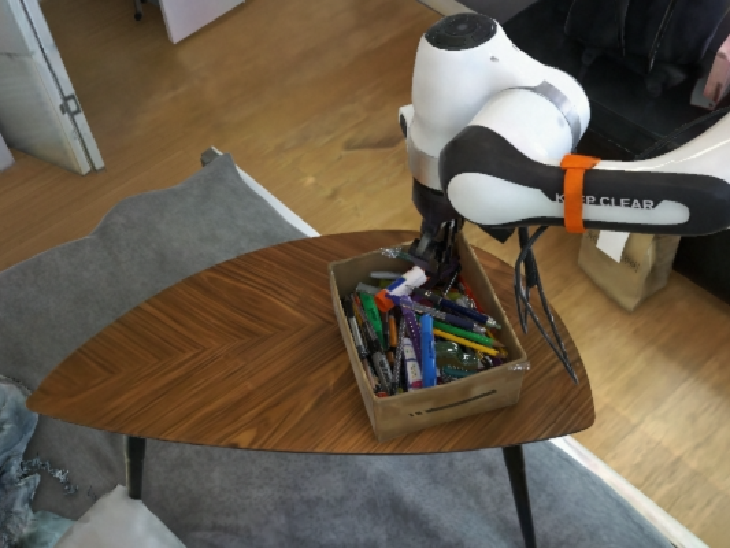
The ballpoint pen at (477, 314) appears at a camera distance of 1.09 metres.
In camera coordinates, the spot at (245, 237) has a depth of 1.95 metres.
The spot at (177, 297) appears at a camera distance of 1.24 metres.
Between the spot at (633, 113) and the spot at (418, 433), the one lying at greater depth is the spot at (633, 113).
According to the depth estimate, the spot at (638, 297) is 2.33 metres from the camera.
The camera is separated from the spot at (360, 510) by 1.52 metres.
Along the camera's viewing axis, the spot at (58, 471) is 1.56 metres out.
